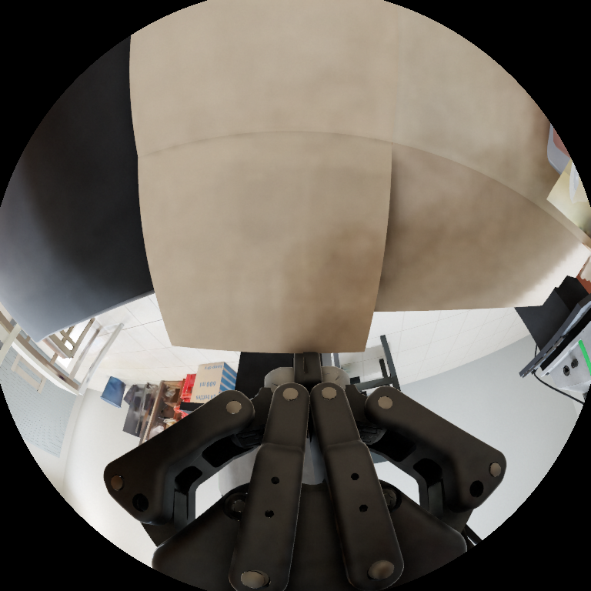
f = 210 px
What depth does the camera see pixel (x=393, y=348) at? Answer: 164.7 cm
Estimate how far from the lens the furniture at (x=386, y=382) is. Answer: 125.2 cm
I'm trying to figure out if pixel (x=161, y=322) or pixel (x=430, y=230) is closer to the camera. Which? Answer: pixel (x=430, y=230)
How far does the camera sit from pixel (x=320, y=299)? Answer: 7.4 cm
